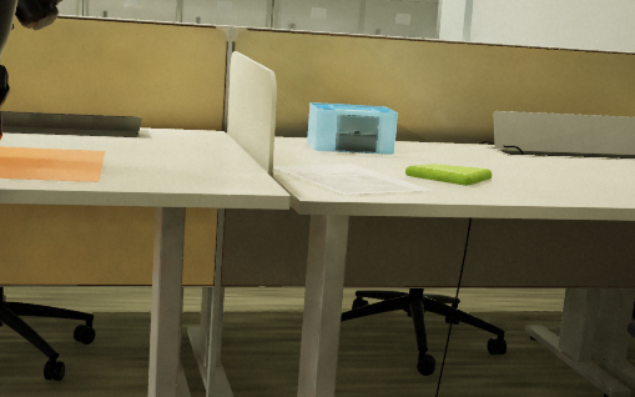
What is the Euclidean distance between the orange folder at [29, 161] and the light blue desk organizer at [333, 120]?

0.76 meters.

Which has more distance from the camera: the white paper sheet at [332, 175] or the grey cable grommet lid at [135, 134]?

The grey cable grommet lid.

is the light blue desk organizer at [333, 120] behind pixel [625, 119] depth-wise
(Y/N)

N.

What's the distance to the orange folder at [29, 161] from the camera position?

1.87 meters.

What's the distance to pixel [316, 147] from the camera position?

2.35 meters.

Along the viewing direction, how far away is pixel [6, 126]?

2.31 meters.

What's the distance to pixel [324, 150] from the camera position?

2.35 meters.

I need to know which is nearer the camera, pixel [324, 313] or pixel [82, 315].

Pixel [324, 313].

